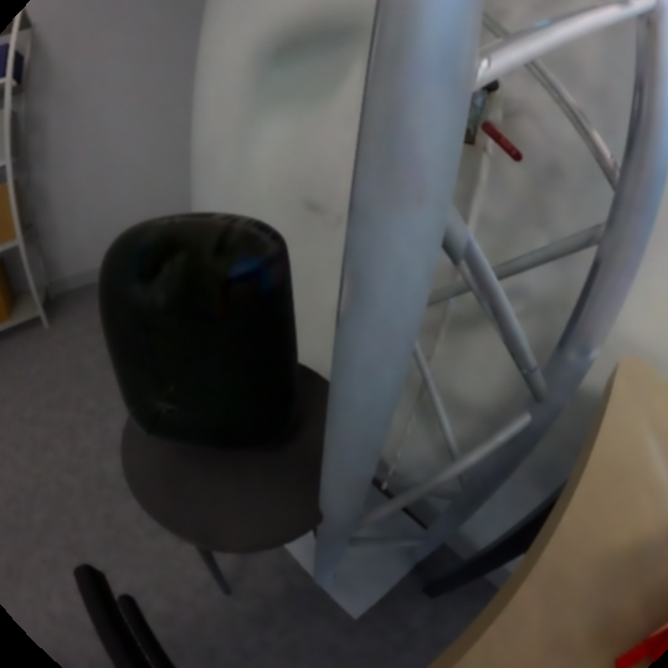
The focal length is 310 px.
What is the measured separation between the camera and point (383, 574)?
2.082 ft

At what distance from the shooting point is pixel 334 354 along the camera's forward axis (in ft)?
0.63

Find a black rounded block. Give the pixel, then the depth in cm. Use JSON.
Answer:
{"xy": [196, 281], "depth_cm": 19.6}

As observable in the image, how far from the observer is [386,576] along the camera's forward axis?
2.062ft

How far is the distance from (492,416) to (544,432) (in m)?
0.20

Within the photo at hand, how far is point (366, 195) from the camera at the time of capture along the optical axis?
127mm

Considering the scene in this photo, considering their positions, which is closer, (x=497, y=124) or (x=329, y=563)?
(x=497, y=124)

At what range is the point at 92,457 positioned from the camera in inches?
31.03

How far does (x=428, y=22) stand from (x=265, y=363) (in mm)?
247

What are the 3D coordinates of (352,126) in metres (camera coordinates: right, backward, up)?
(0.032, -0.569, 0.445)

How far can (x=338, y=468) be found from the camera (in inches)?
9.54

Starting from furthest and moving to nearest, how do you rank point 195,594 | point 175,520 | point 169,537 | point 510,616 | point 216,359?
point 169,537 > point 195,594 > point 175,520 > point 216,359 > point 510,616

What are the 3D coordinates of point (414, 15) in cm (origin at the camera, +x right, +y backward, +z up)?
(2.9, -7.4, 12.4)

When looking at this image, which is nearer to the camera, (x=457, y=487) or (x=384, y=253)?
(x=384, y=253)

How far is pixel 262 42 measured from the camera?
0.73m

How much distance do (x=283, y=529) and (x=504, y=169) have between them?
548mm

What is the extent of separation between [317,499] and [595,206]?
0.50 metres

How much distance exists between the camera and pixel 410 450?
73.8 cm
